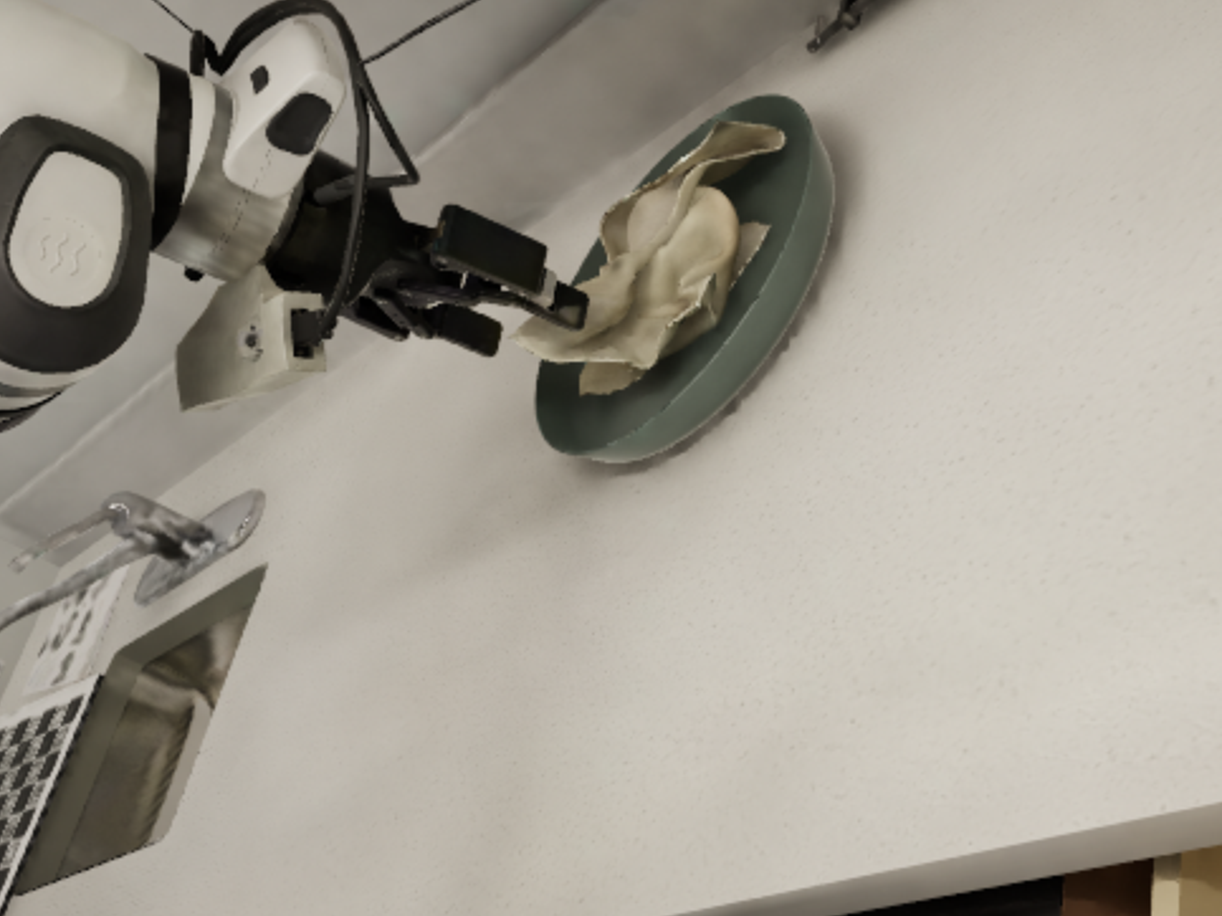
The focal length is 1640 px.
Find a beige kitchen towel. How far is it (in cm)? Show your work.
Location: (686, 231)
Edge pixels: (582, 371), (770, 126)
Span in the image = √((770 − 582)² + (371 − 126)²) = 309 px
True span ≈ 18.7 cm
Depth = focal length × true span / span in the image = 1640 × 18.7 / 309 = 99.2 cm
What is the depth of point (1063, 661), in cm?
62.7
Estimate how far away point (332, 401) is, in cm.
147.7
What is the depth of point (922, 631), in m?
0.70
